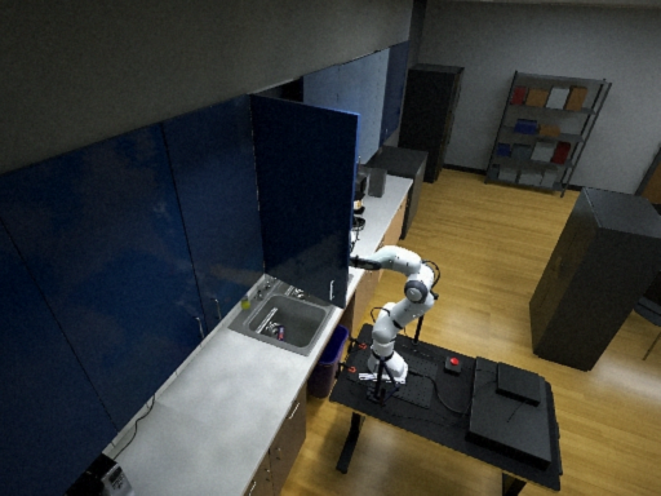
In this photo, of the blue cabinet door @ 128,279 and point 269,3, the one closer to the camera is the blue cabinet door @ 128,279.
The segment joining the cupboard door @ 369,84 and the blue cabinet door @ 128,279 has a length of 225 cm.
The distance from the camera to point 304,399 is 219 cm.
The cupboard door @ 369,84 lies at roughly 265 cm from the camera.
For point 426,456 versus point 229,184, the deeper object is point 426,456.
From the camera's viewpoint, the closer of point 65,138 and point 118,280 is point 65,138.
